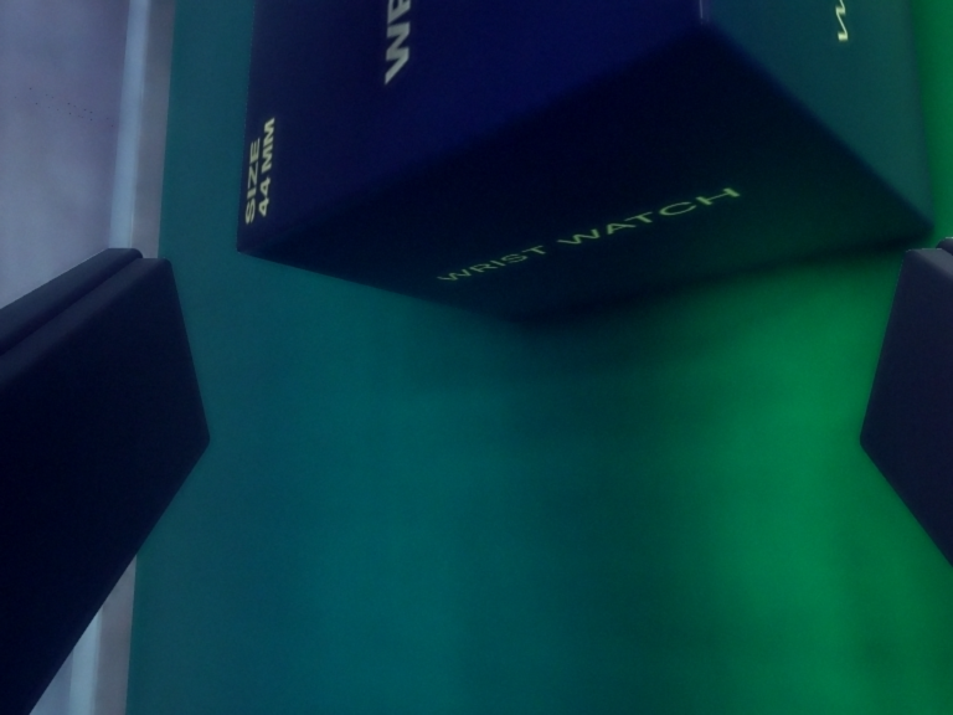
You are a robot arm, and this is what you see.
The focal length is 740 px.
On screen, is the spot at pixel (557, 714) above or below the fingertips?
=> Below
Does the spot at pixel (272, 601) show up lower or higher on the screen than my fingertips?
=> Lower
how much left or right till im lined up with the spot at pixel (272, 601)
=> 7.8 cm left
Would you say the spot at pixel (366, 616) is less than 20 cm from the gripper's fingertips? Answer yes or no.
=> Yes
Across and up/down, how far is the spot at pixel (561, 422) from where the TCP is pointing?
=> 1.0 cm right, 5.3 cm down
